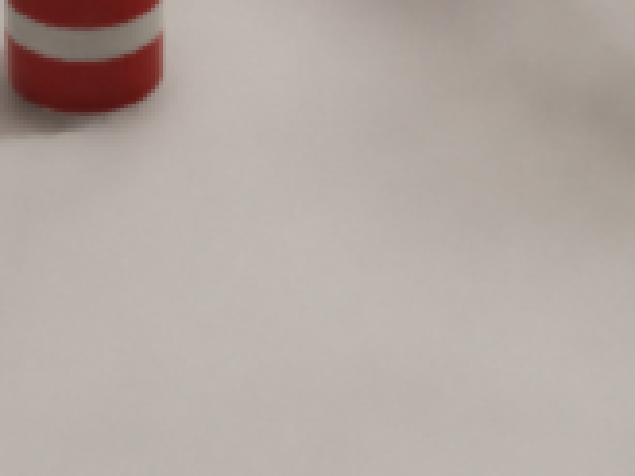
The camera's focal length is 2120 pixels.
Distance from the point at x=586, y=195 to the point at x=257, y=148, in cm?
13.7 centimetres.

Is it the case that the point at x=183, y=446 is closer to the camera than the point at x=257, y=148?
Yes.

please estimate depth for the point at x=451, y=288
(Unit: cm)
83.3 centimetres.

